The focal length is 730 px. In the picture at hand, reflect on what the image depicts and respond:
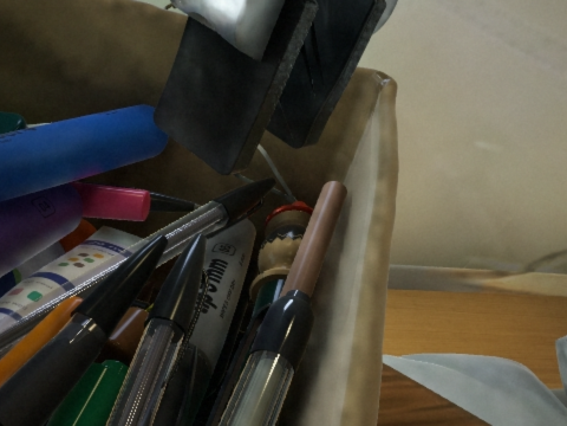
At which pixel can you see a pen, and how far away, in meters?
(267, 393), 0.144 meters

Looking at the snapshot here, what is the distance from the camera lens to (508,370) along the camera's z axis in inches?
30.16

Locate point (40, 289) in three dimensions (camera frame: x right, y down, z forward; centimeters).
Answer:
(-6.0, 1.9, 17.9)

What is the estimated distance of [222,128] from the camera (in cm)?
13.6

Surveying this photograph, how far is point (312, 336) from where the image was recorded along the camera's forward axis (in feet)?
0.620

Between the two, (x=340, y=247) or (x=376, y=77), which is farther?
(x=376, y=77)

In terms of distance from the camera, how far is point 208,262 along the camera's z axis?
205 millimetres

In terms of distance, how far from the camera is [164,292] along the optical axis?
155 mm

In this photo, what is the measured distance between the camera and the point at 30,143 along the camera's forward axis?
186mm

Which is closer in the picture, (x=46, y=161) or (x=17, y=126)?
(x=46, y=161)

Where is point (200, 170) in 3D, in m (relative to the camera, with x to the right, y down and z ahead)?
(-0.029, -0.015, 0.252)

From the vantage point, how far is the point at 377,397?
10.2 centimetres

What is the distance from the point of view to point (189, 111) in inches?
5.49

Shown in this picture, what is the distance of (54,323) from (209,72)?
0.064 metres

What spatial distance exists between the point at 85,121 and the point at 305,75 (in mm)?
83

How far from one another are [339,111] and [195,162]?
0.177ft

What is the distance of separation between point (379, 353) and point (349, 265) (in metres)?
0.056

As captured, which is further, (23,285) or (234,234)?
(234,234)
